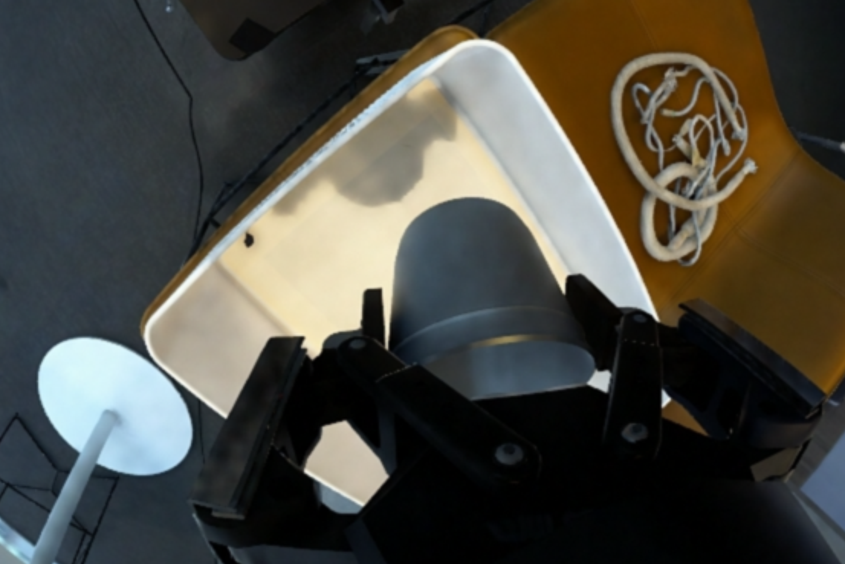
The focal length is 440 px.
| the thick white rope at (674, 248) side relative to gripper (left/right) | right |
| the thick white rope at (674, 248) range from camera | 458 millimetres |
